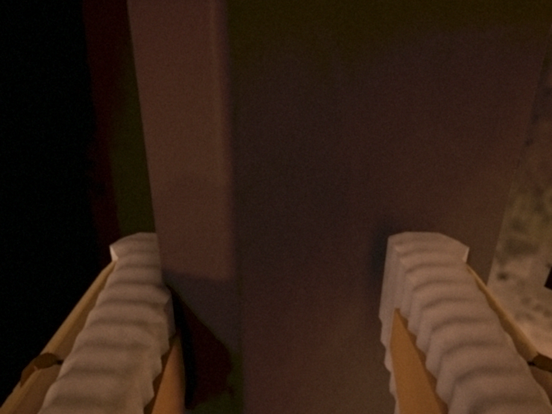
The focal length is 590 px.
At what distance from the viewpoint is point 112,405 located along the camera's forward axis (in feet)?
0.250

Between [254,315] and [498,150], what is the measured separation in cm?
10.9

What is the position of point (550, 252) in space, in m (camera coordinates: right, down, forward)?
(0.289, 0.048, 0.621)

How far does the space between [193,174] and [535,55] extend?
0.422ft

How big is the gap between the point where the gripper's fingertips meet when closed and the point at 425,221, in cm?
3.7

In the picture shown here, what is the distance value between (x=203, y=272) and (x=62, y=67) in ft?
0.880

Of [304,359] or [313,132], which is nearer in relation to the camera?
[313,132]

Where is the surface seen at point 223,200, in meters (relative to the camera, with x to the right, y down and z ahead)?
(-0.007, -0.001, 0.085)

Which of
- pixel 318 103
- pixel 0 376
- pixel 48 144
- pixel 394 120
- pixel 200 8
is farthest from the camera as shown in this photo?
pixel 0 376

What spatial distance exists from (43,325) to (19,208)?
0.131m

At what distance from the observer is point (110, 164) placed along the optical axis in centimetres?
33.5

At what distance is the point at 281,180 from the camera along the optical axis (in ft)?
0.305

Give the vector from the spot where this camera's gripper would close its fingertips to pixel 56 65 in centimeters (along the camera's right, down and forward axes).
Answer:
(-12.5, -9.3, 18.6)

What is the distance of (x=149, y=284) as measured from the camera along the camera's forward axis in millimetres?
103

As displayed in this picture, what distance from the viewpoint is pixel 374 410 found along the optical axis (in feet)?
0.562

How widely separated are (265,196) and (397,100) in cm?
3.9

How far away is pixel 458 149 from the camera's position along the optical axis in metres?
0.150

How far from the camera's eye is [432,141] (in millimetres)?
135

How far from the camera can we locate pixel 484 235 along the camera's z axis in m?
0.198

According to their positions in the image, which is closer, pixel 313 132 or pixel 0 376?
pixel 313 132

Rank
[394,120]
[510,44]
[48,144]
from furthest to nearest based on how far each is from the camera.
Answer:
[48,144], [510,44], [394,120]

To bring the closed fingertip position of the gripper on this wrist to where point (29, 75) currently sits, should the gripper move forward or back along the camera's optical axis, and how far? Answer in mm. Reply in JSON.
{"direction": "forward", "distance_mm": 211}

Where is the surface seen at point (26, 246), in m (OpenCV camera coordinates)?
(-0.200, 0.031, 0.475)

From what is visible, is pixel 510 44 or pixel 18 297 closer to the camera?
pixel 510 44

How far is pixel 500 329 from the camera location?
0.091 metres

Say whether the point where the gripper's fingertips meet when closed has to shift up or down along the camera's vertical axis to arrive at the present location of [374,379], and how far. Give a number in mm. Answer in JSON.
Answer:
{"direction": "down", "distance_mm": 33}

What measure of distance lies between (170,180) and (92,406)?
35mm
